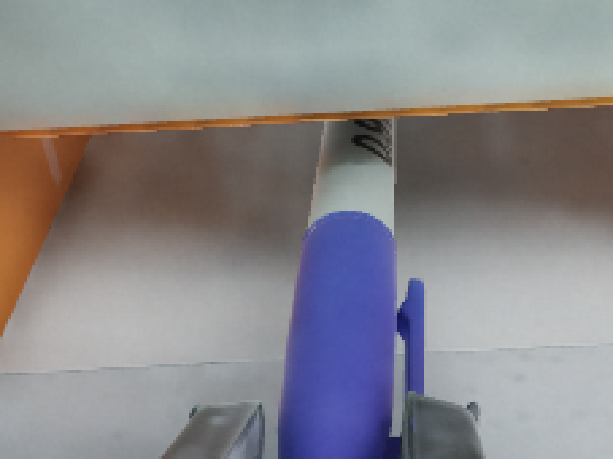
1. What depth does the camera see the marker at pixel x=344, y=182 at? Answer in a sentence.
From where the picture was taken, the marker at pixel x=344, y=182 is about 154 millimetres away.
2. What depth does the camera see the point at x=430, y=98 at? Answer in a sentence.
From where the picture was taken, the point at x=430, y=98 is about 143 millimetres away.
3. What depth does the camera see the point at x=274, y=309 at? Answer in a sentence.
From where the picture was taken, the point at x=274, y=309 is about 183 millimetres away.
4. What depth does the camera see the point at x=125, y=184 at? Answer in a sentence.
From where the picture was taken, the point at x=125, y=184 is about 217 millimetres away.
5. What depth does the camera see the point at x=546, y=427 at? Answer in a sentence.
From where the picture was taken, the point at x=546, y=427 is about 156 millimetres away.
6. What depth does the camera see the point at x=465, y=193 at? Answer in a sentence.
From where the picture was taken, the point at x=465, y=193 is about 201 millimetres away.
